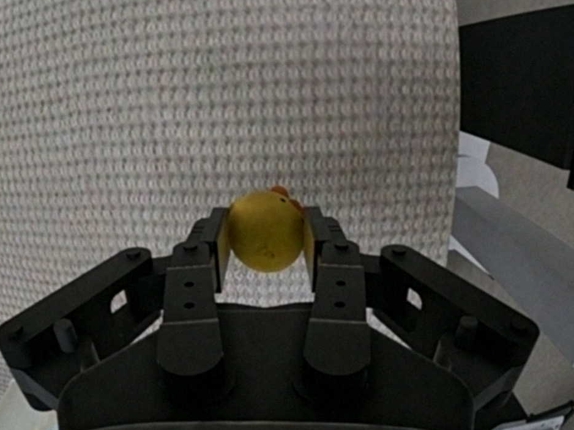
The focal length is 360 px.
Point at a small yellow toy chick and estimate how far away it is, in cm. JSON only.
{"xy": [265, 217], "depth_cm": 14.2}
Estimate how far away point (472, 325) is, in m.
0.069
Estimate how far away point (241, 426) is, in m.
0.026
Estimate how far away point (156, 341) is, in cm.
7.1
